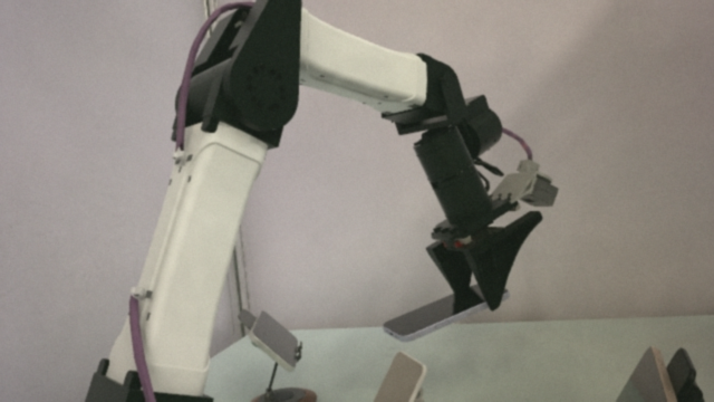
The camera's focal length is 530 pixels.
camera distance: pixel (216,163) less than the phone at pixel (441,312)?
yes

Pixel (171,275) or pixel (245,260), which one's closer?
pixel (171,275)

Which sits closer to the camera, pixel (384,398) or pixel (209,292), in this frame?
pixel (209,292)

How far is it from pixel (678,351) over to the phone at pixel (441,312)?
255 millimeters

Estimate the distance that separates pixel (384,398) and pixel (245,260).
748 millimeters

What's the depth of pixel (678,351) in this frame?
417 millimeters

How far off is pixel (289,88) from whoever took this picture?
424 millimeters

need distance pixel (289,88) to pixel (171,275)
169 millimeters

